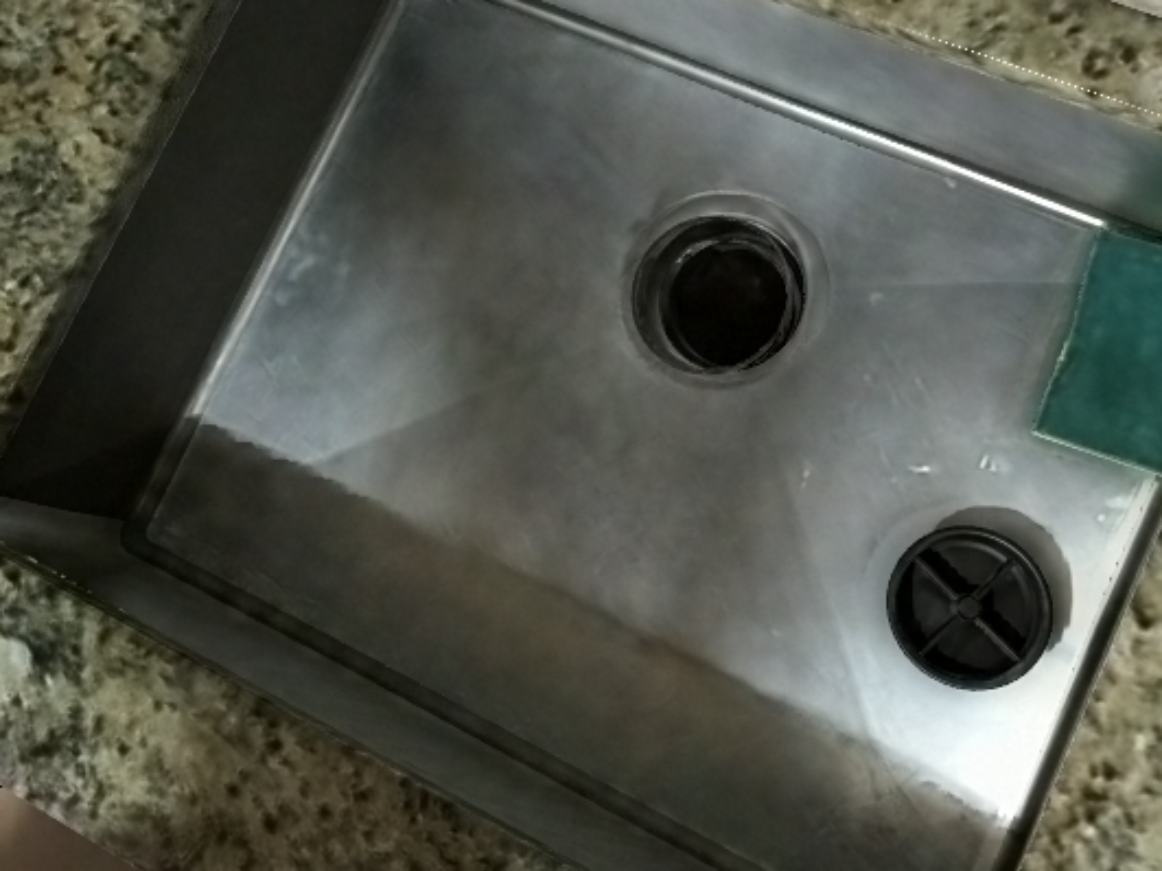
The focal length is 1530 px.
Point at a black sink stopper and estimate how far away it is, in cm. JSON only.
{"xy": [977, 600], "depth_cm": 76.0}
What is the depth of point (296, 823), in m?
0.678
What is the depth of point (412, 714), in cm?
80.2
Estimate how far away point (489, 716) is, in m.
0.825
